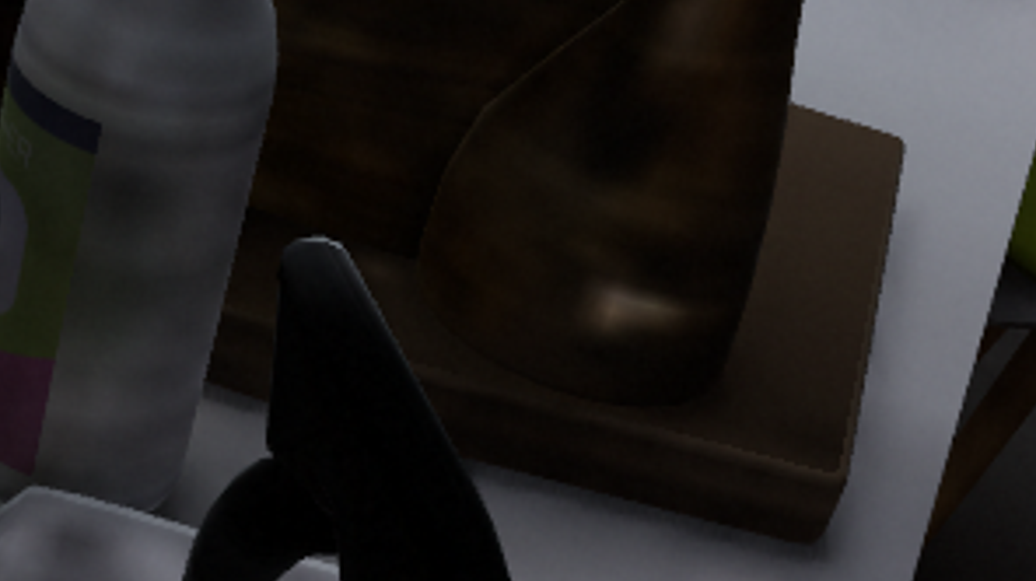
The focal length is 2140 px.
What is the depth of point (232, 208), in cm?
52.9
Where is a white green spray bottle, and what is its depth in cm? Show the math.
Position in the image: (113, 334)
Edge pixels: (11, 64), (265, 129)
Apparent size = √((265 - 11)² + (129 - 64)²) = 262 px
Physical size ≈ 6.2 cm
Depth = focal length × physical size / apparent size = 2140 × 6.2 / 262 = 50.6 cm
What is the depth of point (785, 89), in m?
0.64
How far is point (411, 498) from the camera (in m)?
0.27
